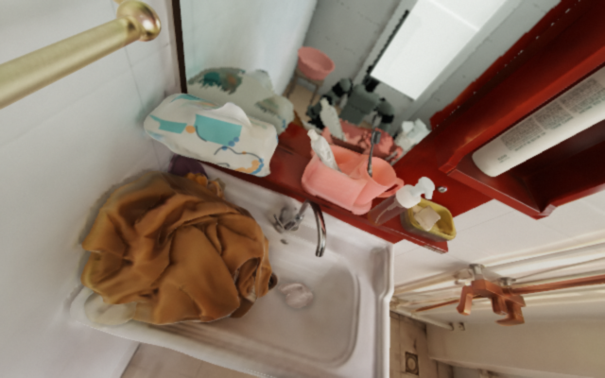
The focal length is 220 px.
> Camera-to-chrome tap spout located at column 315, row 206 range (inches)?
22.6
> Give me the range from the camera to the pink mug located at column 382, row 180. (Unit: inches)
20.7
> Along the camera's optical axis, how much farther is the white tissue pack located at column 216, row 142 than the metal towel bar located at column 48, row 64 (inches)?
12.6
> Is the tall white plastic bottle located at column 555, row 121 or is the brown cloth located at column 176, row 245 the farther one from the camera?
brown cloth
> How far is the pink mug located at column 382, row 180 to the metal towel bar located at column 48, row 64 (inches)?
20.7
